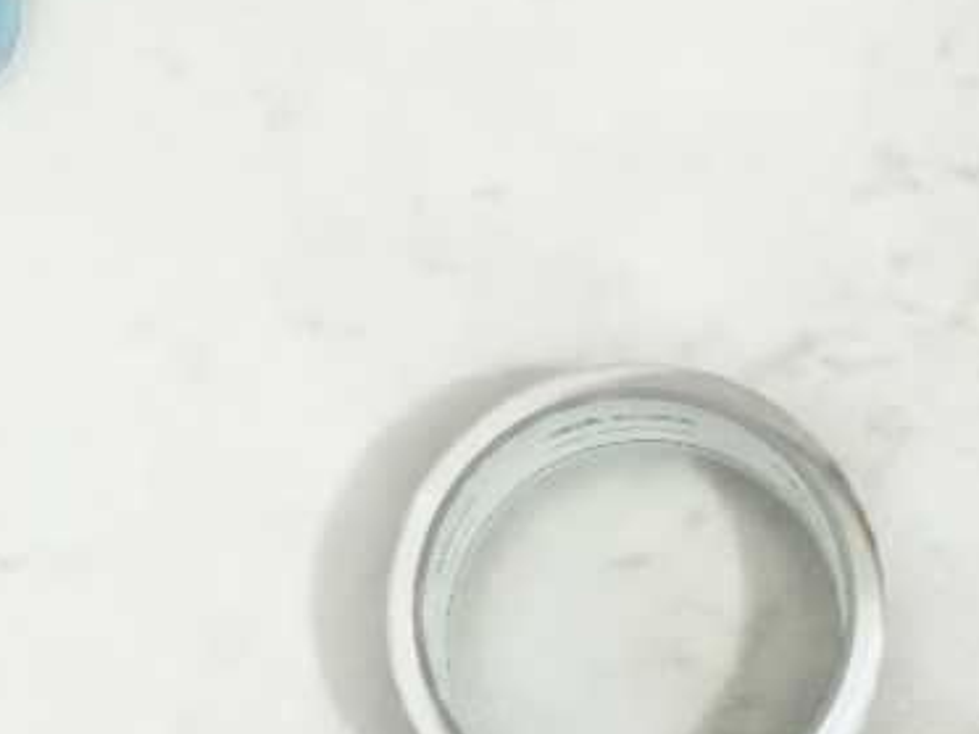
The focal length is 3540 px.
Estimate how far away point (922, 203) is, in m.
0.687
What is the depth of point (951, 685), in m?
0.678
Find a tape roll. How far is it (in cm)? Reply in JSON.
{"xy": [706, 424], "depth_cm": 65.1}
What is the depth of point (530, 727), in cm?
68.3
